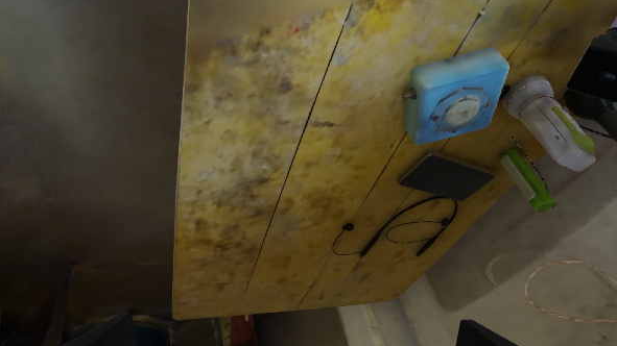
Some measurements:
How far does the hand have to reach forward to get level with the blue square box at (442, 92)? Answer in inches.

14.9 in more.

How far away is the surface at (615, 96) from the hand's fingertips? Answer in inches.

It's 14.6 in.

How far must the end effector travel sideways and vertically to aim directly at the blue square box at (442, 92)? Answer in inches.

Move the gripper 6.7 in to the right and 0.4 in up.

Homework: given the wrist camera view, must the robot's hand move up or down to point directly at the surface at (573, 85)?

Should be up.

How do I reposition the tool tip sideways and up or down so it's aimed at the surface at (573, 84)? Answer in inches.

Needs 9.5 in to the right and 1.3 in up to point at the surface at (573, 84).

lateral delta fingertips to the surface at (573, 85)
Answer in inches.

Should be 9.5 in to the right.

